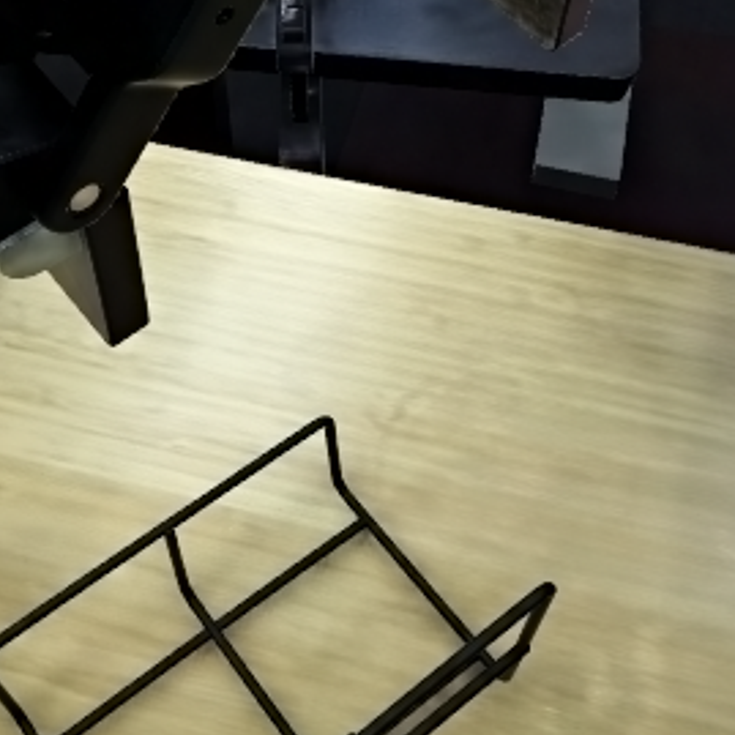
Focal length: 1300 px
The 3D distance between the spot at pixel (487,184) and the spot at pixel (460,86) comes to 82.7 centimeters.
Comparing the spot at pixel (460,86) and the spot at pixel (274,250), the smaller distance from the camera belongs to the spot at pixel (274,250).
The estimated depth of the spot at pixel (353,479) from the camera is 47.2 centimeters.
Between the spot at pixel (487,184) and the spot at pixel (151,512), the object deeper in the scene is the spot at pixel (487,184).
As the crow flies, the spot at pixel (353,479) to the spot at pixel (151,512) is 7.4 centimeters.
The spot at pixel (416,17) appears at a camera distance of 65.7 centimeters.
